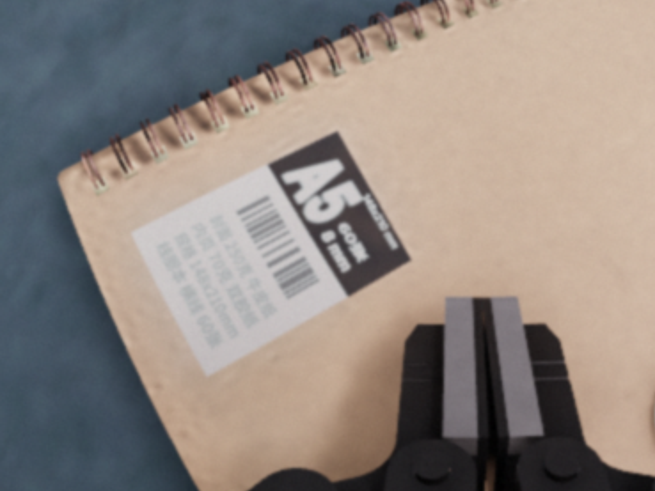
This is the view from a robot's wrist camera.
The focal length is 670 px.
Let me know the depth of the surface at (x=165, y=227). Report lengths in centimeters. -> Roughly 15.7 centimetres from the viewpoint.
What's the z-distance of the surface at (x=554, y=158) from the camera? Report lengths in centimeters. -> Somewhere near 16.6 centimetres.
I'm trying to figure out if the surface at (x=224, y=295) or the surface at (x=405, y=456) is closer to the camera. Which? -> The surface at (x=405, y=456) is nearer the lens.
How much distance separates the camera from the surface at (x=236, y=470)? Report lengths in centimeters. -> Approximately 14.5 centimetres.
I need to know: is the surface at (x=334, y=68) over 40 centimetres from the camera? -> No
